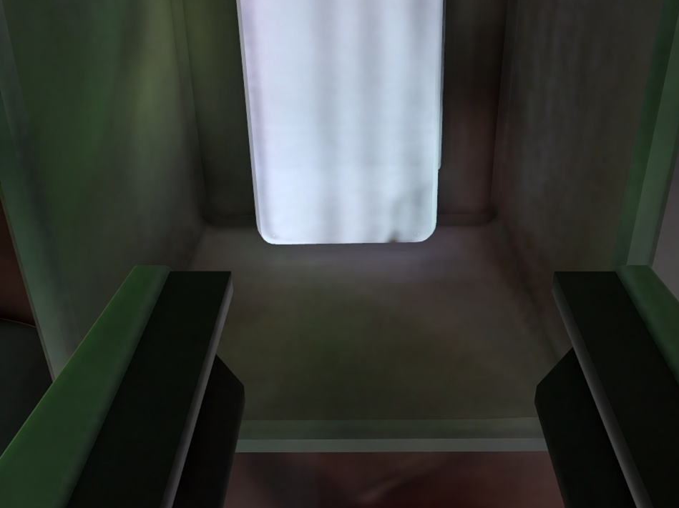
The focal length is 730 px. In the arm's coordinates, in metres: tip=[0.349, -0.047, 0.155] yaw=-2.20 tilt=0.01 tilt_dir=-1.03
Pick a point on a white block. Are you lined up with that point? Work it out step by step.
White block: pixel (364, 144)
Spot straight below the gripper: (375, 39)
Offset right in the picture ~ -0.004 m
Offset up in the picture ~ -0.036 m
Picture right, in the arm's axes = (cos(yaw), sin(yaw)) = (cos(-2.20), sin(-2.20)) = (-0.589, -0.808)
Picture up, in the arm's axes = (-sin(yaw), cos(yaw)) = (0.808, -0.589)
Move = offset right * picture right + offset up * picture up = -0.004 * (-0.589, -0.808) + (-0.036) * (0.808, -0.589) = (-0.027, 0.024) m
New position = tip + move = (0.349, -0.047) + (-0.027, 0.024) = (0.322, -0.023) m
Length of the move = sqrt((-0.027)**2 + 0.024**2) = 0.036 m
Lined up (within 0.02 m)? 0.036 >= 0.02, so no
